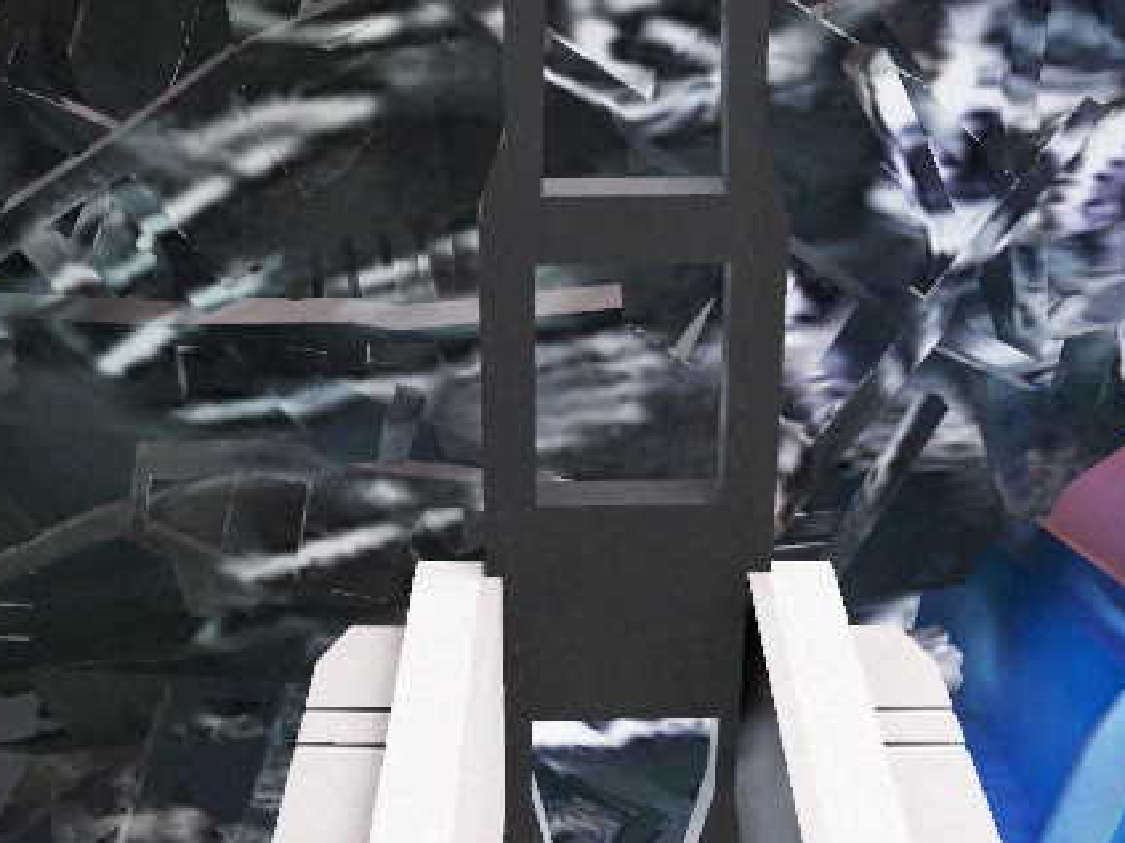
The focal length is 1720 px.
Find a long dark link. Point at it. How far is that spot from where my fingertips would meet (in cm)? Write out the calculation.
Where the fingertips would meet: at (622, 710), depth ≈ 13.5 cm
Long dark link: at (578, 623), depth ≈ 13.4 cm
Ahead = object depth - fingertip depth = 13.4 - 13.5 = -0.1 cm
Right of the fingertips ≈ -0.3 cm
Down from the fingertips ≈ -0.7 cm
Straight-line distance = sqrt(ahead^2 + right^2 + down^2) = sqrt((-0.1)^2 + (-0.3)^2 + (-0.7)^2) = 0.8 cm
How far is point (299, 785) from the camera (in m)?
0.12
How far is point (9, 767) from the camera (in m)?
0.25
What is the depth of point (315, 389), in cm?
21.5
